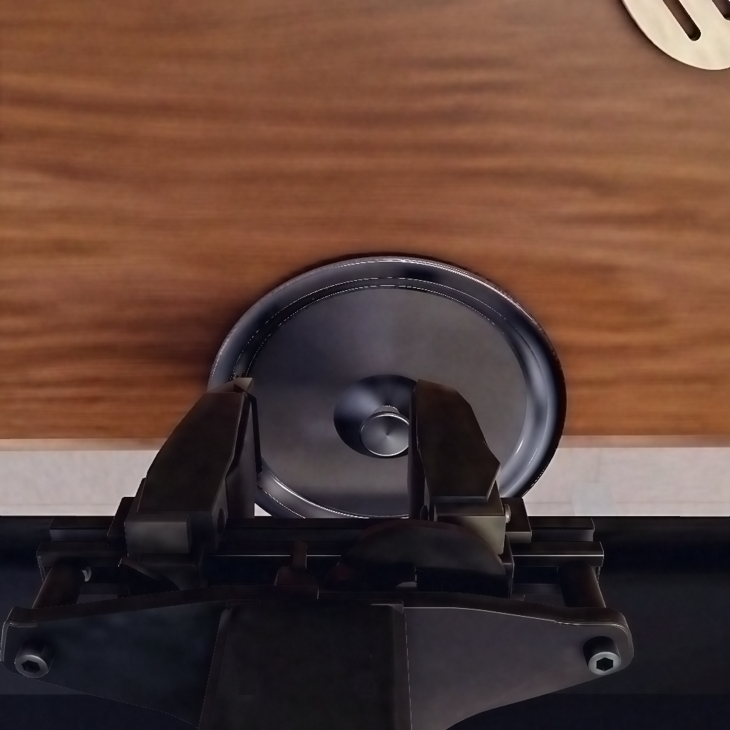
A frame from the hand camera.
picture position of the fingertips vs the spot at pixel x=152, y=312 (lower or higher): Lower.
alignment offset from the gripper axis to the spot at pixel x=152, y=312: Left: 0.05m, up: 0.01m.
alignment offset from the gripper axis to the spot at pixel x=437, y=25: Right: 0.02m, up: 0.08m.
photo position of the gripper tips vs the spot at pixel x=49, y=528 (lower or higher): Higher.
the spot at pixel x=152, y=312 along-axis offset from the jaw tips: 0.04m.
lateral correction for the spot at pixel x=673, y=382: Right.
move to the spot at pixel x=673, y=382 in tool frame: Right: 0.09m, down: 0.01m, forward: 0.04m.
